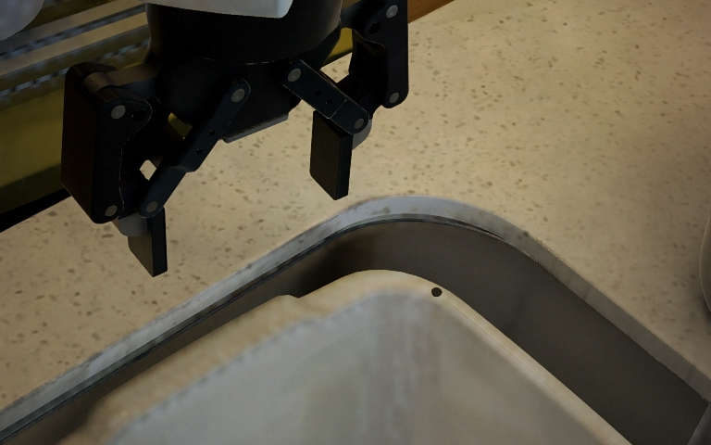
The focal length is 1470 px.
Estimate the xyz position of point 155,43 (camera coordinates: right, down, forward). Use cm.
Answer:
(-7.4, -6.7, 54.8)

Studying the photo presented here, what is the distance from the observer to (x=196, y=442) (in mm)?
826

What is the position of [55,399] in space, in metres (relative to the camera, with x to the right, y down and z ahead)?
(-0.156, 0.092, 0.765)

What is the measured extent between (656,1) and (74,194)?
58.4cm

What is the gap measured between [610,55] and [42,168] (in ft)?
1.353

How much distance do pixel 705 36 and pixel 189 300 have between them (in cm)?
43.3

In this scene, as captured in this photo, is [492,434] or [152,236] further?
[492,434]

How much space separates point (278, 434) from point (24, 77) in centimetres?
37.0

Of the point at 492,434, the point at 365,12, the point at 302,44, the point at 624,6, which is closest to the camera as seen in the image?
the point at 302,44

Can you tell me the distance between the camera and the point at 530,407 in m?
0.845

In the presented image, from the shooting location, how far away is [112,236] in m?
0.817

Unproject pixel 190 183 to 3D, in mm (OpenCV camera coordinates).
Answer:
(-96, -23, 854)

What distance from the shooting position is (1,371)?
0.746 meters

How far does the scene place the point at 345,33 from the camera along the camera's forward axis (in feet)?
4.003

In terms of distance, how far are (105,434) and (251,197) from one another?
0.547 feet

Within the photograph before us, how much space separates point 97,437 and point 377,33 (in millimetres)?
292

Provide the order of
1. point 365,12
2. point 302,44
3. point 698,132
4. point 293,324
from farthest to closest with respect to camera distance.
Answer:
point 698,132
point 293,324
point 365,12
point 302,44

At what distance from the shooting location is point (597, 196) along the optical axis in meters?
0.894

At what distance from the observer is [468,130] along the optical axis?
3.012 feet

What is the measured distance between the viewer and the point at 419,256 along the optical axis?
90.7 centimetres

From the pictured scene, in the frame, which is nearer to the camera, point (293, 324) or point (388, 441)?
point (293, 324)

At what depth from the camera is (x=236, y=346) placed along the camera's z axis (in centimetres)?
80.8

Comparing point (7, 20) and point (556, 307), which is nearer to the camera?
point (556, 307)
